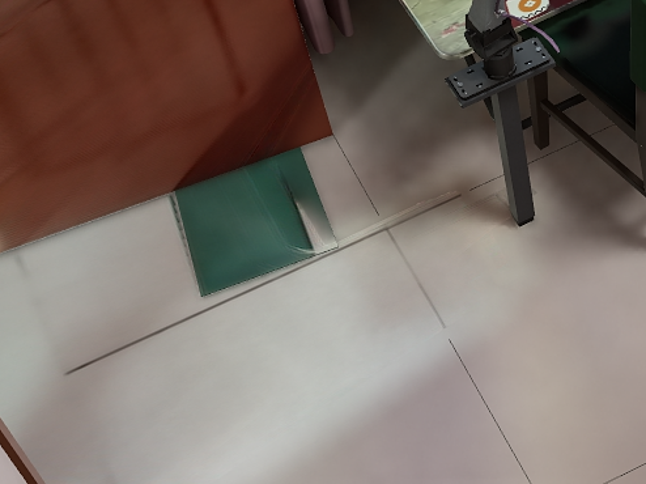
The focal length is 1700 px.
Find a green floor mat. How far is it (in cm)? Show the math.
Pixel: (233, 238)
Edge pixels: (188, 244), (318, 197)
Size in the image = sqrt((318 - 188)^2 + (244 - 197)^2) = 138 px
Physical size: about 31.7 cm
Distance = focal length * physical size / size in the image = 1700 * 31.7 / 138 = 390.5 cm
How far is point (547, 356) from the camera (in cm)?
359.6
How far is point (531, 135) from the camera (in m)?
3.954
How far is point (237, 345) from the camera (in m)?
3.714
